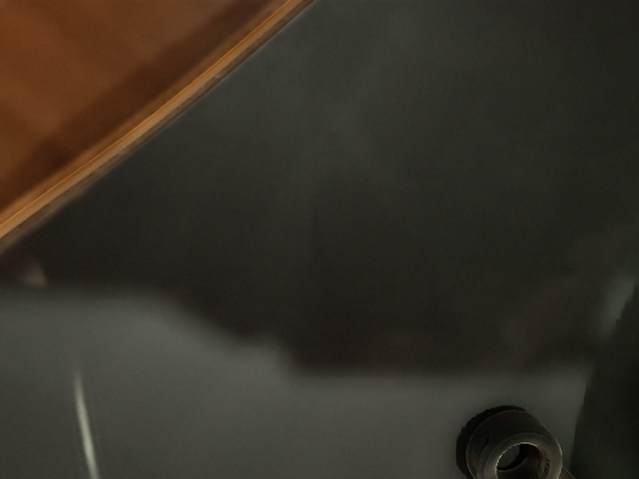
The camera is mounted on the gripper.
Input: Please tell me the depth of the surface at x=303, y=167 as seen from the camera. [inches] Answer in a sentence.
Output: Relative to the camera, the surface at x=303, y=167 sits at a depth of 6.3 inches.
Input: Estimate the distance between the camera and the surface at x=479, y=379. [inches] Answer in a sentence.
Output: Seen from the camera, the surface at x=479, y=379 lies at a depth of 7.0 inches.
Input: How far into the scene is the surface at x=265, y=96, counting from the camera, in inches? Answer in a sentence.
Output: The scene depth at the surface at x=265, y=96 is 6.1 inches.
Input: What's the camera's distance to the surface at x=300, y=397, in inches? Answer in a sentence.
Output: The estimated depth of the surface at x=300, y=397 from the camera is 6.7 inches.
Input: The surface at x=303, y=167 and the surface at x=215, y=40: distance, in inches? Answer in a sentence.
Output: The estimated distance from the surface at x=215, y=40 to the surface at x=303, y=167 is 1.1 inches.
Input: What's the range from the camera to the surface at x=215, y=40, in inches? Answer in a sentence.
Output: In camera coordinates, the surface at x=215, y=40 has a depth of 6.4 inches.
